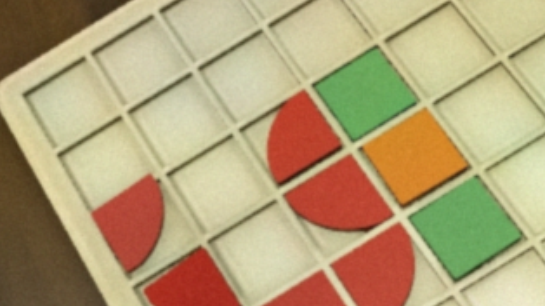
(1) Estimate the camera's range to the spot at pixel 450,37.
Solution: Estimated at 40.5 cm.
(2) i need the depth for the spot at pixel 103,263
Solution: 39.1 cm.
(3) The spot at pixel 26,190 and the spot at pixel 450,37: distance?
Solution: They're about 15.6 cm apart.
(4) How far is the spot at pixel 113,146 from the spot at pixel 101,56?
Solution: It's about 3.7 cm.
